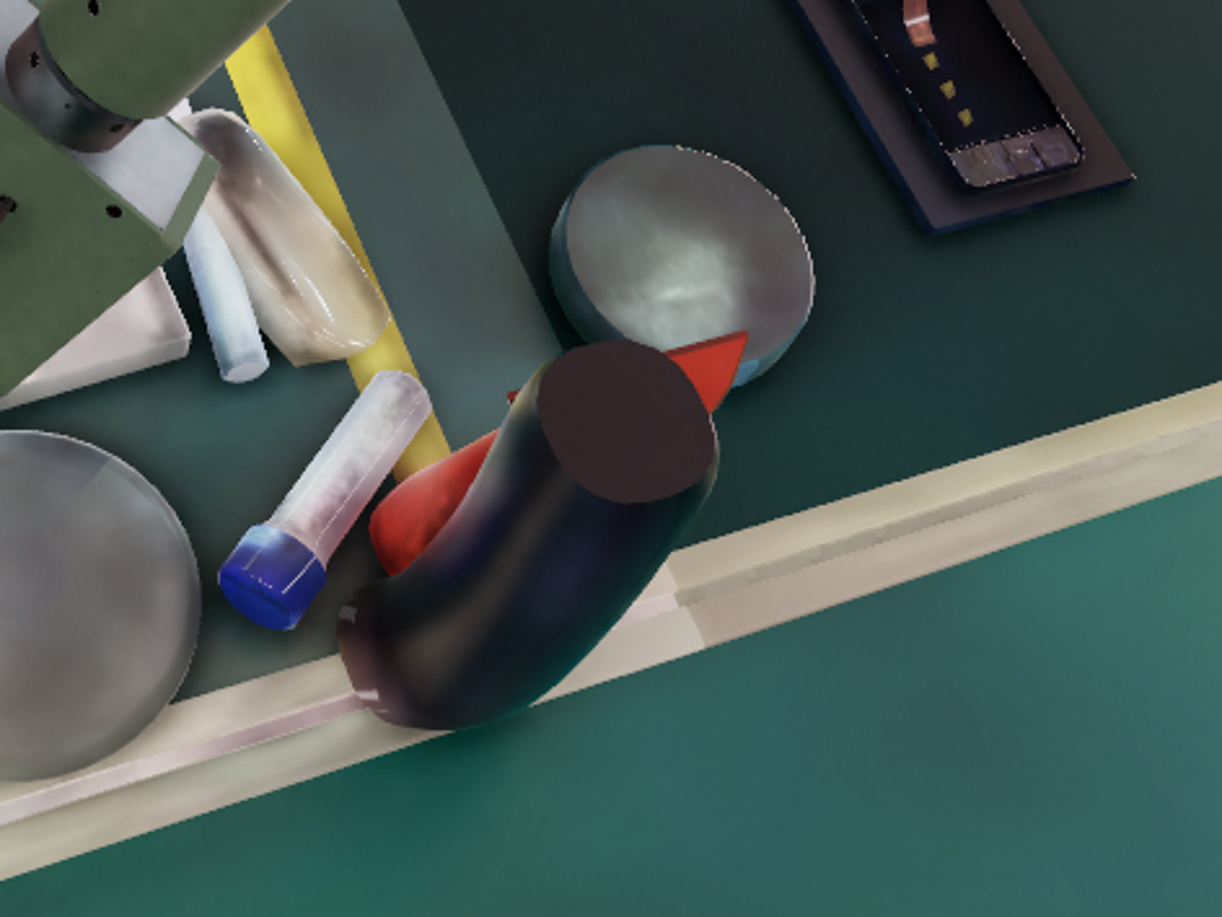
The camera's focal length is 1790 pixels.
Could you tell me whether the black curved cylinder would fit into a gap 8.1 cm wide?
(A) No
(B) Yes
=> B
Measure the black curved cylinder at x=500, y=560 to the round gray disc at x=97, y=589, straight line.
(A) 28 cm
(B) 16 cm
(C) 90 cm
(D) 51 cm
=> B
